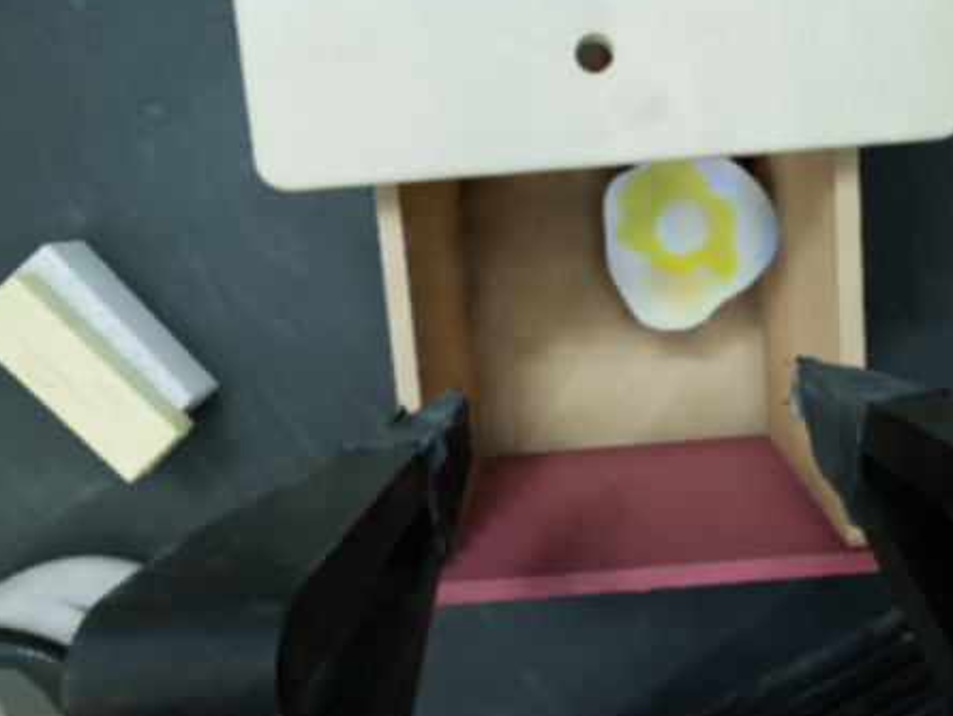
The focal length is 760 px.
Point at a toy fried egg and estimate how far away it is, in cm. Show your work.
Position in the image: (692, 209)
Edge pixels: (606, 251), (779, 237)
Size in the image = sqrt((779 - 606)^2 + (251 - 237)^2) = 174 px
True size ≈ 5.2 cm
Depth = focal length * true size / size in the image = 760 * 5.2 / 174 = 22.7 cm
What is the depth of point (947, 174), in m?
0.267
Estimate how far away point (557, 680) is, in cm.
29.2
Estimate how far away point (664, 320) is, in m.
0.233
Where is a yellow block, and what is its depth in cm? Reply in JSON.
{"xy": [108, 412], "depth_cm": 24.9}
